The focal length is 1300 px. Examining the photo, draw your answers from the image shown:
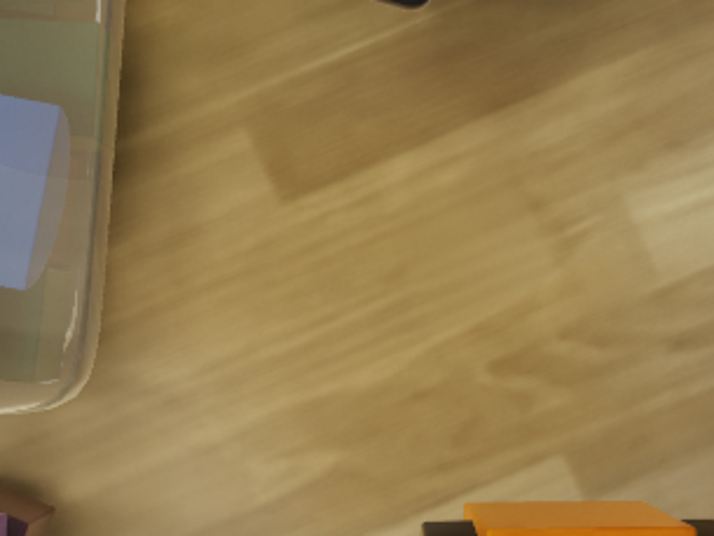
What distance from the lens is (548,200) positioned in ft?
1.02

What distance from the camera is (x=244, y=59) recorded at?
31.2 centimetres

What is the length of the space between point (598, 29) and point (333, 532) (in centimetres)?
13.5

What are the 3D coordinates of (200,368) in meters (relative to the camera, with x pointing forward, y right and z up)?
(0.308, -0.037, -0.024)

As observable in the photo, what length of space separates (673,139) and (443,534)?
17.3 cm

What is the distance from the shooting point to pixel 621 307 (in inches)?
12.14

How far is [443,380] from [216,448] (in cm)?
5.6

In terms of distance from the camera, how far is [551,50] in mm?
311

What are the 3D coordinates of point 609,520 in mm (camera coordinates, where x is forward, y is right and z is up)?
(160, 31, -31)

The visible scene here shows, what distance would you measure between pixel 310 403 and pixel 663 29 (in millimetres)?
123

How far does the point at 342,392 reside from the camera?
30.8 cm

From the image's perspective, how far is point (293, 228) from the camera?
31.0 cm

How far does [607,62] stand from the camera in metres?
0.31

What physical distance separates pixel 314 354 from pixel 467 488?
48mm

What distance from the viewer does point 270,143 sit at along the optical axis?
0.31 m

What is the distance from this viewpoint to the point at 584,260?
309mm

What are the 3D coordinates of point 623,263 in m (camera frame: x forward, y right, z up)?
(0.309, 0.063, 0.001)
